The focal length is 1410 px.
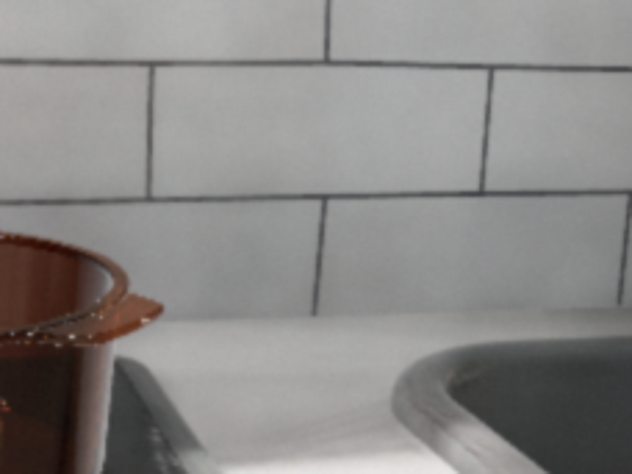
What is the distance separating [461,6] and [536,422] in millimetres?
119

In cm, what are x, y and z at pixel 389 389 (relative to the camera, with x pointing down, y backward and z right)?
(3.7, -34.6, 1.8)

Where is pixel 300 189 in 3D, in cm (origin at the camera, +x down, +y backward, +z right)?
(-1.3, -39.8, -0.4)

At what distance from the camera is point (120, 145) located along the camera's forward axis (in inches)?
14.89

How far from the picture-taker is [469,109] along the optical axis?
1.341 feet

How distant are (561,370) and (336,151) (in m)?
0.088

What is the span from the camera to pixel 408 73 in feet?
1.313

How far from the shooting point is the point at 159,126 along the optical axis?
38.1cm

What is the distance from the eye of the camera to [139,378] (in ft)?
1.081

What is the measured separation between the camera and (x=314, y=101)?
0.393 meters

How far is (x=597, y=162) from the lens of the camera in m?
0.426

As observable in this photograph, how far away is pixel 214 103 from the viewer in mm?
384

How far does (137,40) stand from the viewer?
1.226 feet

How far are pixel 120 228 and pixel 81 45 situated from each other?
0.166 feet

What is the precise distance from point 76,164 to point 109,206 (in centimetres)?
1.5

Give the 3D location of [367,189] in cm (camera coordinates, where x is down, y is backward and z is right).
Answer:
(-1.3, -40.4, 1.5)

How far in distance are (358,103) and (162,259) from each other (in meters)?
0.070
